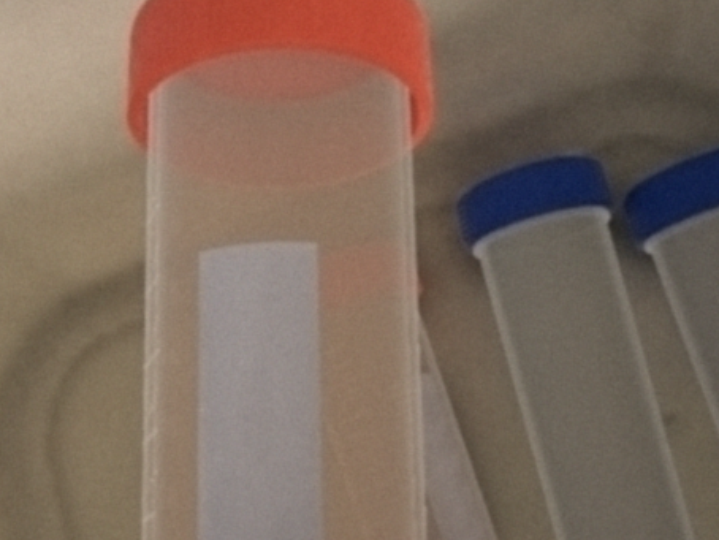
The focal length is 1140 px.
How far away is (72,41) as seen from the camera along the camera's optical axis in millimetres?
200

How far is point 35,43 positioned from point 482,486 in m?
0.15

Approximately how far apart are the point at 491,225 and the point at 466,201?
0.034 feet

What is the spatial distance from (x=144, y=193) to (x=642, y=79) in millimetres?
125

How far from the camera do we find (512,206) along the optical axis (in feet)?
0.86

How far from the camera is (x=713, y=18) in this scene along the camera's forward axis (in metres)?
0.26

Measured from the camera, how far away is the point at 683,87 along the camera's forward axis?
29.2 cm

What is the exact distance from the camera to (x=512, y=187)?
0.862 feet

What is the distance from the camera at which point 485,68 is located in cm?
26.5

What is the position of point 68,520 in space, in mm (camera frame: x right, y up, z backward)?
(-77, -66, -293)

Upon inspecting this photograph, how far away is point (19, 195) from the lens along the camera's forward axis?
241 millimetres

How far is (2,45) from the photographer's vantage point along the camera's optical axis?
19.3cm

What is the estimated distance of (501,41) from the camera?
0.840 feet

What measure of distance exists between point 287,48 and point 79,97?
0.362 feet

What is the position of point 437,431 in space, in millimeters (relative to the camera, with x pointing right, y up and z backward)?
(18, -37, -260)

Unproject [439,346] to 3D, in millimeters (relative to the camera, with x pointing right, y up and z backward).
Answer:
(20, -19, -292)
